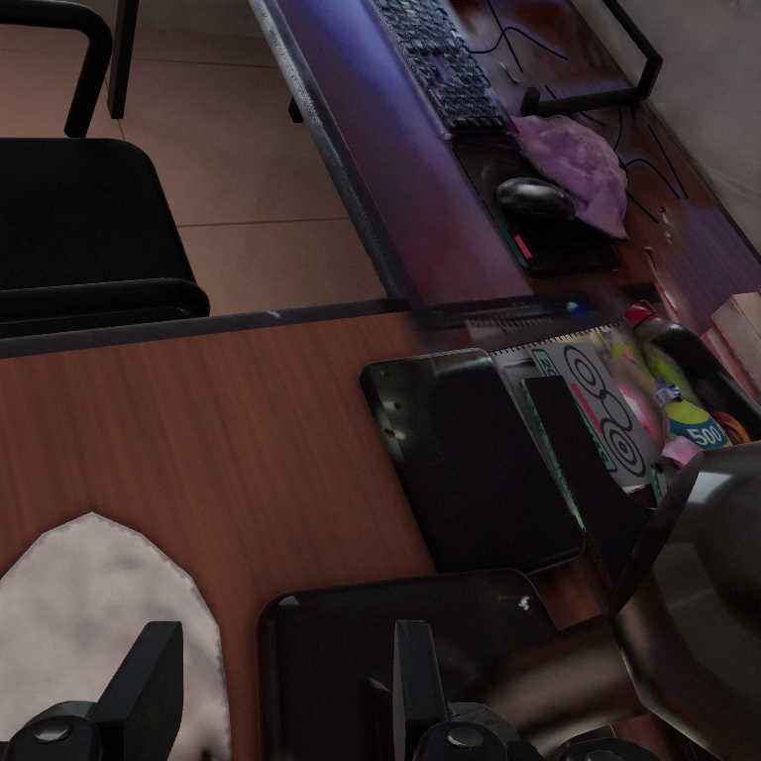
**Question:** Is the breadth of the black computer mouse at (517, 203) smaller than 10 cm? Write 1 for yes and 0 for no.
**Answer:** 1

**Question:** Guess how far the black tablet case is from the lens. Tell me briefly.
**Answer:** Depth: 77.1 cm.

